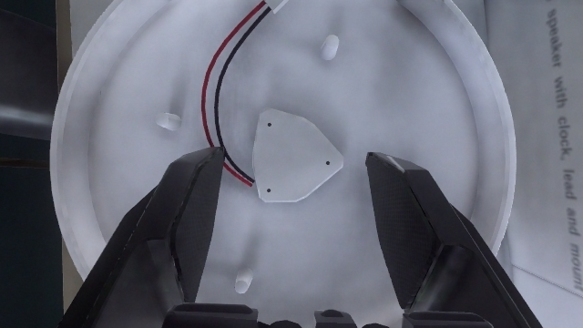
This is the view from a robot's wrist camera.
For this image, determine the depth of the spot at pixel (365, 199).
12.3 cm

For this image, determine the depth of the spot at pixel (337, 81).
12.2 cm

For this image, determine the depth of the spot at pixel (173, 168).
7.6 cm

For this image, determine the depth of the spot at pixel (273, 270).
12.4 cm

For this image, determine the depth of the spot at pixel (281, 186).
11.5 cm

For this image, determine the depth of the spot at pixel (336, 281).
12.4 cm

